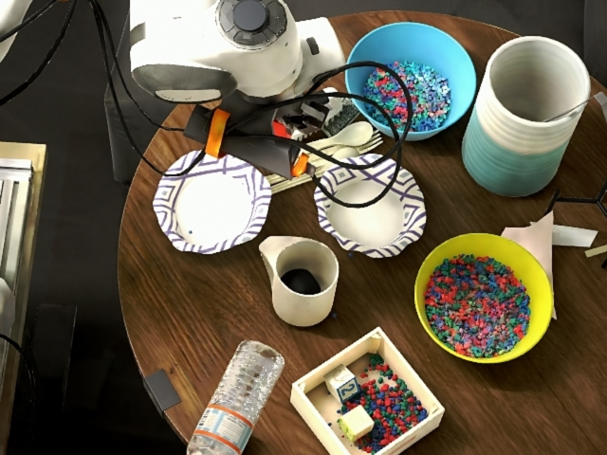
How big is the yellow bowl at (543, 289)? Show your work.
Physical size ≈ 17.4 cm
Edge pixels: (414, 298), (552, 298)
Size in the image = 552 − 414 = 138 px
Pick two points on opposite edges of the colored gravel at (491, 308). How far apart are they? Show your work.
Physical size ≈ 13.8 cm
Edge pixels: (424, 300), (531, 313)
Size in the image = √((531 − 424)² + (313 − 300)²) = 108 px
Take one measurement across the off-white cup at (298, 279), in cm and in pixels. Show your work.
Physical size ≈ 11.8 cm
Edge pixels: (298, 236), (298, 325)
Size in the image = 325 − 236 = 89 px
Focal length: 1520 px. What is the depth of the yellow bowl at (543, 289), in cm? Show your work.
Distance from the camera = focal length × physical size / size in the image = 1520 × 17.4 / 138 = 191.7 cm
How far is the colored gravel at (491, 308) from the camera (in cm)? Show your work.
Distance from the camera = focal length × physical size / size in the image = 1520 × 13.8 / 108 = 194.2 cm
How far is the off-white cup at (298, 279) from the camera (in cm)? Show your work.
Distance from the camera = focal length × physical size / size in the image = 1520 × 11.8 / 89 = 201.5 cm
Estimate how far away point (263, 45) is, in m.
1.529
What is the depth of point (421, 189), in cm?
203.0
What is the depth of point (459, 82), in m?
2.067
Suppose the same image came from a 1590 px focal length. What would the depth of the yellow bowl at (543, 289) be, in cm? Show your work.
Distance from the camera = focal length × physical size / size in the image = 1590 × 17.4 / 138 = 200.5 cm
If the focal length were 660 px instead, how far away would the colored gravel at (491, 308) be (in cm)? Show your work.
Distance from the camera = focal length × physical size / size in the image = 660 × 13.8 / 108 = 84.3 cm
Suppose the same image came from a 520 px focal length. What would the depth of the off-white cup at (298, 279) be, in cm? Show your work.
Distance from the camera = focal length × physical size / size in the image = 520 × 11.8 / 89 = 68.9 cm
